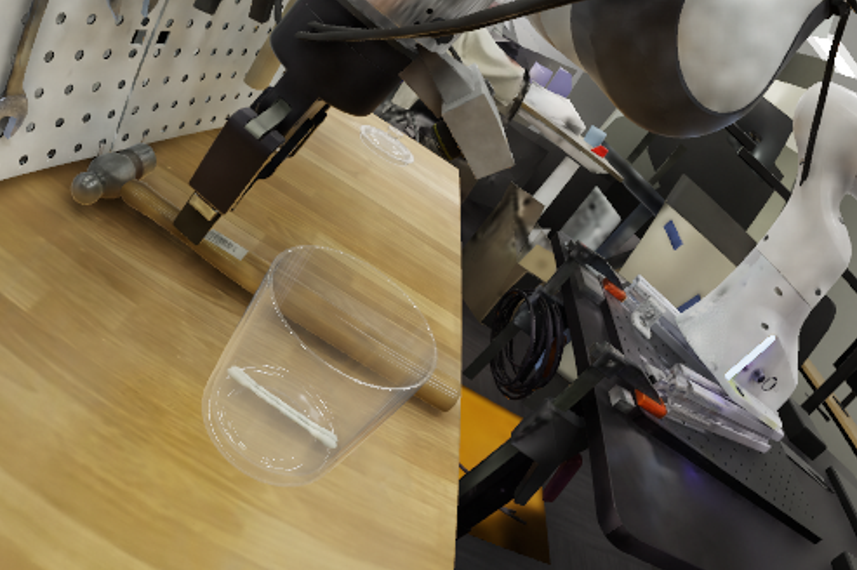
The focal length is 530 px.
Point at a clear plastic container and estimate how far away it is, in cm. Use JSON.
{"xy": [324, 327], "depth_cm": 29.3}
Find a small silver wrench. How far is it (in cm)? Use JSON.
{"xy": [14, 108], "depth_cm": 26.0}
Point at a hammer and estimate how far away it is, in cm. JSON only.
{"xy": [89, 186], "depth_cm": 31.3}
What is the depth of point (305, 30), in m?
0.25
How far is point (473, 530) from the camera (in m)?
1.23
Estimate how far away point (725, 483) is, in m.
0.44
